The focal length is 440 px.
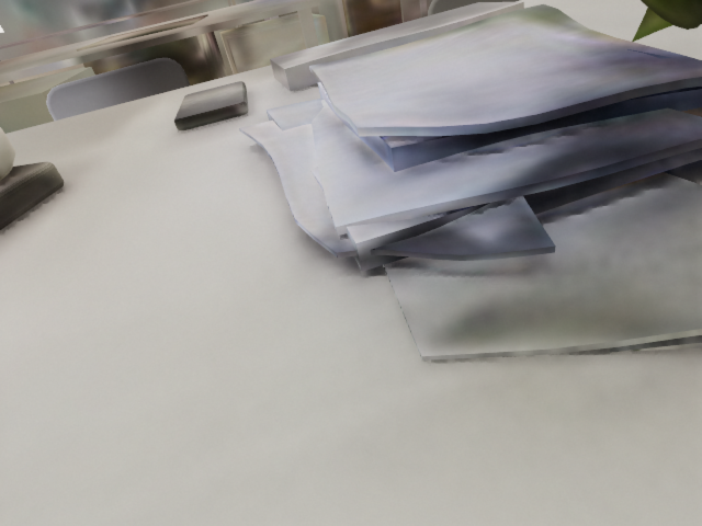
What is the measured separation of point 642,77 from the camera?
25.4 cm

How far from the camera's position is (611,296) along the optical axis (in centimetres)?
16.2

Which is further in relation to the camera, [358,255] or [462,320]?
[358,255]

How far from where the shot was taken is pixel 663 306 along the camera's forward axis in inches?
5.97

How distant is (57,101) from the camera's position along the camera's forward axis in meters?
1.316

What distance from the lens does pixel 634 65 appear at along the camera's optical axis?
0.919ft

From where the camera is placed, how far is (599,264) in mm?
178

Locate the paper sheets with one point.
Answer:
[439, 91]

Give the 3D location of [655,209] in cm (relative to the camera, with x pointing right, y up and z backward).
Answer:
(14.0, 2.4, -20.2)

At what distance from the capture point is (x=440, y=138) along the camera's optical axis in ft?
0.767

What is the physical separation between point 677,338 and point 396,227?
0.112 meters

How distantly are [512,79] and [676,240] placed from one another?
160 mm

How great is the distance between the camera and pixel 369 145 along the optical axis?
283mm

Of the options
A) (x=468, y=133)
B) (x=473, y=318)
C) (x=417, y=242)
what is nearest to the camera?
(x=473, y=318)

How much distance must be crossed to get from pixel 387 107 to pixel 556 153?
110 millimetres

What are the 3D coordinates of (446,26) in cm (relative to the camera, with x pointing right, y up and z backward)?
(12.6, 31.1, -57.8)

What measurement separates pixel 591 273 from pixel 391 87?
0.234m

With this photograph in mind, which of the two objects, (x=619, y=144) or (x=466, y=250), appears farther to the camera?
(x=619, y=144)

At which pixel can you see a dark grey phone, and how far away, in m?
(231, 103), 0.497 m
